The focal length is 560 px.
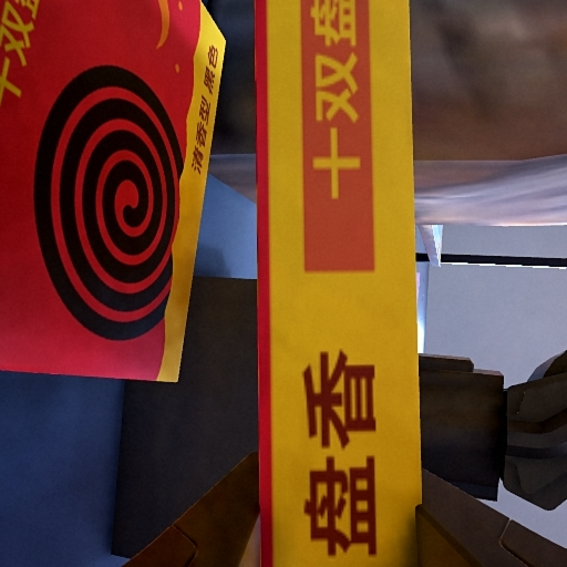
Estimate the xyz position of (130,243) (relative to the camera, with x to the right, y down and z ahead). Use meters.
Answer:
(-0.044, -0.012, 0.162)

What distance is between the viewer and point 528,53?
300 millimetres

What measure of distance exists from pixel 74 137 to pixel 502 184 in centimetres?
26.8

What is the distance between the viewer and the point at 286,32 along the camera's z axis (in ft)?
0.270

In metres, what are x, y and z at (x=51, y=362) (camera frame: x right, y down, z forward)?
(-0.055, 0.019, 0.133)

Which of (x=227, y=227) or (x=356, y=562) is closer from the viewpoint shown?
(x=356, y=562)

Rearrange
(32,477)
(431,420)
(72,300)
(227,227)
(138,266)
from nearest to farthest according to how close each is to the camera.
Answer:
(72,300), (138,266), (32,477), (431,420), (227,227)

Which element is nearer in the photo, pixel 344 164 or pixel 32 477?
pixel 344 164

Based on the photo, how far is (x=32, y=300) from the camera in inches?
4.95

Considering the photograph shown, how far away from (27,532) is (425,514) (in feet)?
0.665

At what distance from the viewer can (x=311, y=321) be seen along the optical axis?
0.080 m

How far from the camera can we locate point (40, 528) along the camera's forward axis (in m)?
0.231

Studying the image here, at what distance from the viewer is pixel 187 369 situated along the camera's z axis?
0.896 ft

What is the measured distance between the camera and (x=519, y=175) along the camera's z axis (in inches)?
12.32

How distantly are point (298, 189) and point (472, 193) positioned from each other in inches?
11.95

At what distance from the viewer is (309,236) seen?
8.1 centimetres

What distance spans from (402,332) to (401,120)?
31 mm
